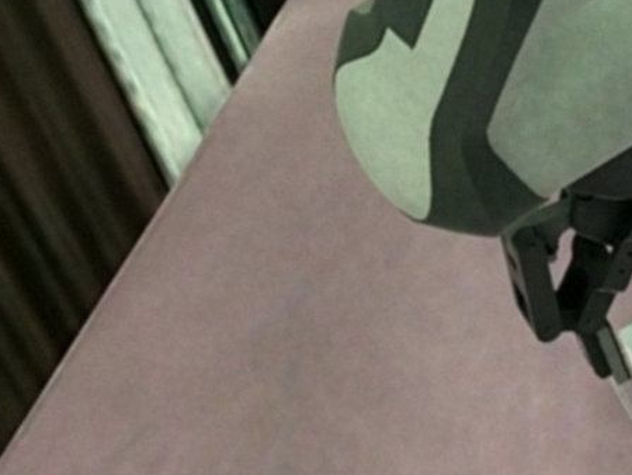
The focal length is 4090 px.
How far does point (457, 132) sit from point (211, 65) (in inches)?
28.15

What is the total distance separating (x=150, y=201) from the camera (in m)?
2.154

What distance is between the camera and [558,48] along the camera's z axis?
148.1cm

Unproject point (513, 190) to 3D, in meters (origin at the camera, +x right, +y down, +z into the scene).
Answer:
(0.072, -0.017, 1.493)

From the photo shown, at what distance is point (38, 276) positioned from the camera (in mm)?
2094

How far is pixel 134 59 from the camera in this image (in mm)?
2110

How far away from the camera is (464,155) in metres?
1.464

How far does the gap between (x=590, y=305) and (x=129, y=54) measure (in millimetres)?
453

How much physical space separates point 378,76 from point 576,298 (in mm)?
285

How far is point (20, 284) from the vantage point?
2.080 m

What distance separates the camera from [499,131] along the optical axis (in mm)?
1464

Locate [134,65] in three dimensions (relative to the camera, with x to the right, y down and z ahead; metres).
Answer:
(-0.094, -0.088, 2.112)

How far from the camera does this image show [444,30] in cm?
140.1

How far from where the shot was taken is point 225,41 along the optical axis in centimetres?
267.2

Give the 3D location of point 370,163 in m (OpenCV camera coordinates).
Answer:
(0.020, -0.027, 1.512)
